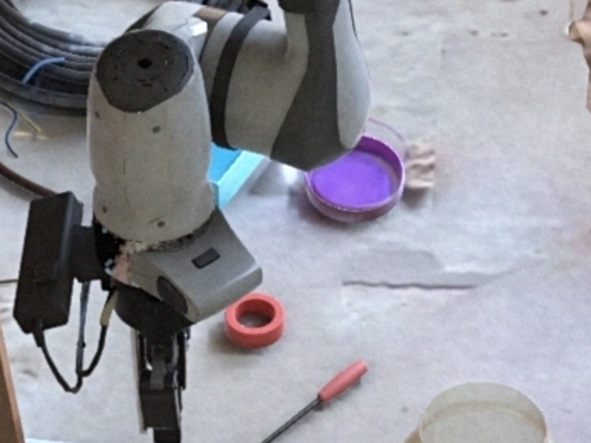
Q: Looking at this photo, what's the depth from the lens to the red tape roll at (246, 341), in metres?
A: Estimated at 2.44 meters.
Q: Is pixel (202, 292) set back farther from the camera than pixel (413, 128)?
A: No.
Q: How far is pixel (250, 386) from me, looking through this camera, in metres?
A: It's roughly 2.41 meters from the lens.
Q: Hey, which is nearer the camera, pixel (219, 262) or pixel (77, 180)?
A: Pixel (219, 262) is the nearer one.
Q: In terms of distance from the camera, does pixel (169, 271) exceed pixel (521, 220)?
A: No.
